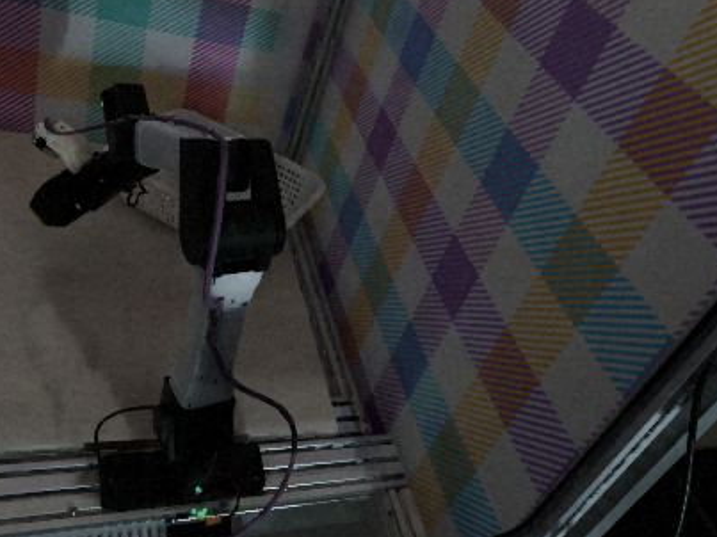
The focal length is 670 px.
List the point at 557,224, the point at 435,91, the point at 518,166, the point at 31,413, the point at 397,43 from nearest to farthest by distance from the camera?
the point at 557,224 → the point at 518,166 → the point at 31,413 → the point at 435,91 → the point at 397,43

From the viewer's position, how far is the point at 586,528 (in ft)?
2.409

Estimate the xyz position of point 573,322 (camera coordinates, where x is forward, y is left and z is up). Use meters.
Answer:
(0.698, -0.230, -0.057)

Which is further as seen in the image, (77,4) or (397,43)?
(77,4)

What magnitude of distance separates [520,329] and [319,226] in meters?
0.706

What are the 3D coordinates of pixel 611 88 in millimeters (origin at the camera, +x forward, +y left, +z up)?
(656, -258, 185)

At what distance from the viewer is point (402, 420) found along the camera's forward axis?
40.73 inches

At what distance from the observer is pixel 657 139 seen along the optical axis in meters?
0.600

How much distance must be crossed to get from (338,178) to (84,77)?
51.9cm

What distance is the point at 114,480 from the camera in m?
0.864

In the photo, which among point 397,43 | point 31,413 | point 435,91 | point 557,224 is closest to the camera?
point 557,224

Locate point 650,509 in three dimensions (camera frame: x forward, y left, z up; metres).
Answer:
(2.138, -0.950, -0.782)

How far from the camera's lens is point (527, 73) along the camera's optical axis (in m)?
0.785

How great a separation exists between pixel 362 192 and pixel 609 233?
0.629 meters

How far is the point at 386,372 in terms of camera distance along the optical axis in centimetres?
109.3

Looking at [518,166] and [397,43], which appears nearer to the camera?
[518,166]

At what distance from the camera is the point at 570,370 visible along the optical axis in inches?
27.57

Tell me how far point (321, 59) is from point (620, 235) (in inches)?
35.50

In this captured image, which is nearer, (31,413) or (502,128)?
(502,128)

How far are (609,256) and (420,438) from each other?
448 mm

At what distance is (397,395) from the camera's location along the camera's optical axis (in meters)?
1.055

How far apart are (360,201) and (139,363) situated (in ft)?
1.523

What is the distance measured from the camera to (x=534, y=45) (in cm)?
77.4
